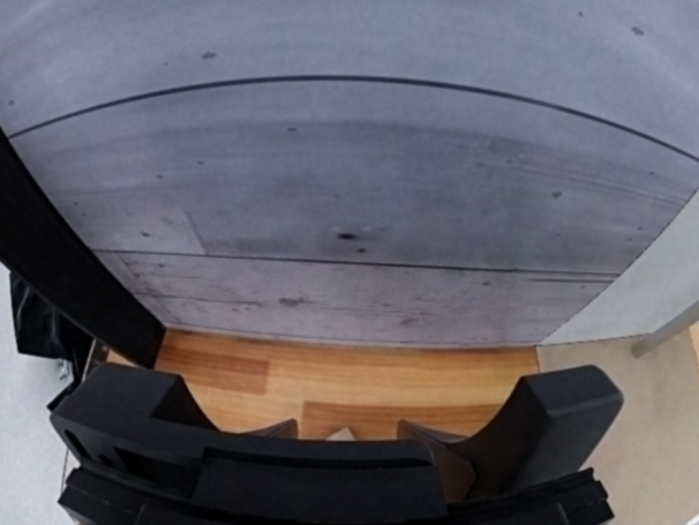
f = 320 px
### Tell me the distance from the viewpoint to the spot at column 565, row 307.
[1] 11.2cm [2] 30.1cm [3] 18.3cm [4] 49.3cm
3

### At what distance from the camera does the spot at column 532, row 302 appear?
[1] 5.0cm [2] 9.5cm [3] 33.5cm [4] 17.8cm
4

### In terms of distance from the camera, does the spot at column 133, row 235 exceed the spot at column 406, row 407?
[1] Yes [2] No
2

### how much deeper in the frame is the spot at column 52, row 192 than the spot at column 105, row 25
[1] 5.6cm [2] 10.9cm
1

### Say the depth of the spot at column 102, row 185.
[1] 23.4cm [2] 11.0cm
2

